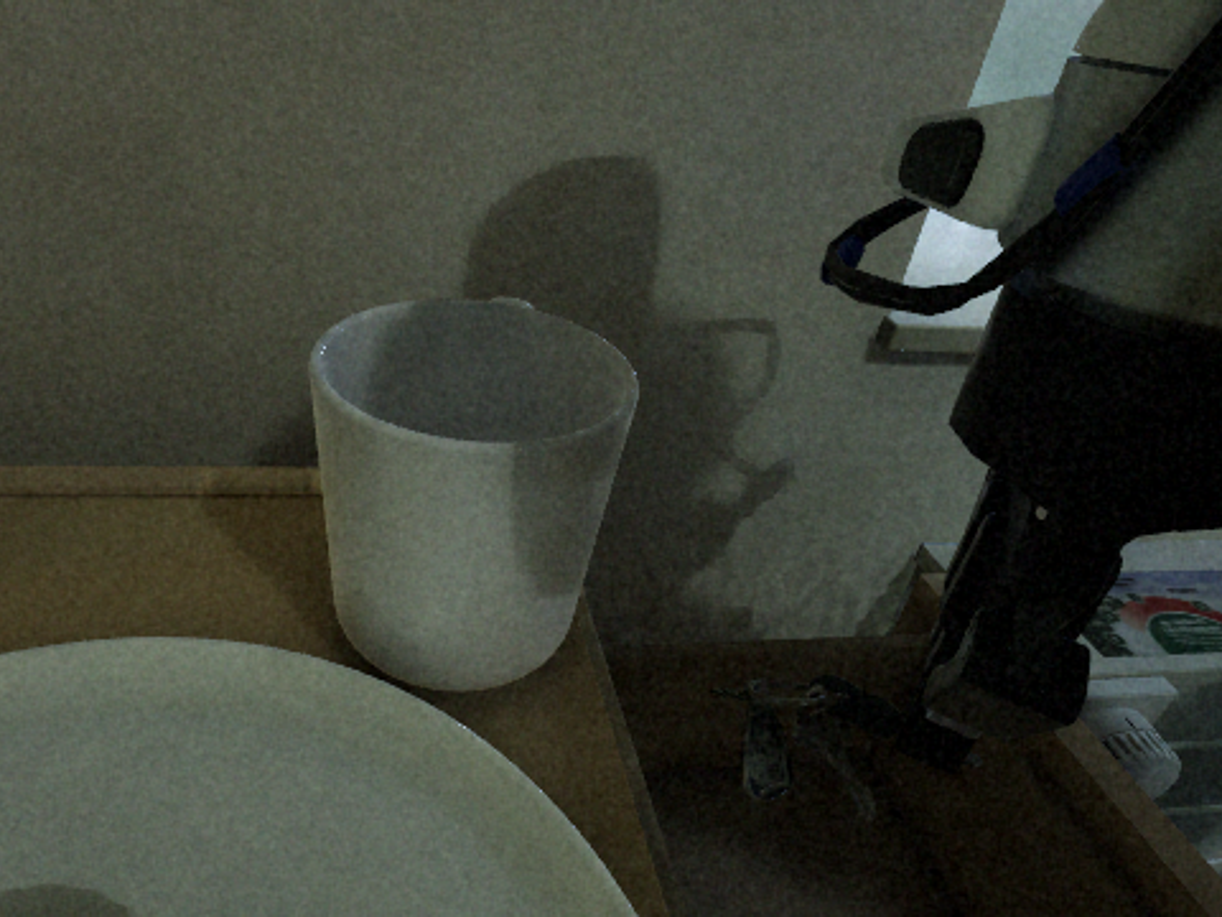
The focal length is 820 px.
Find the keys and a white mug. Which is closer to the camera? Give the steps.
Keys: pixel (826, 737), depth ≈ 30.8 cm
White mug: pixel (495, 538), depth ≈ 21.1 cm
Comparison: 21.1 < 30.8
Answer: white mug
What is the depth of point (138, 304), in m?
0.41
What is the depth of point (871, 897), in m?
0.40
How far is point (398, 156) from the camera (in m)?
0.38
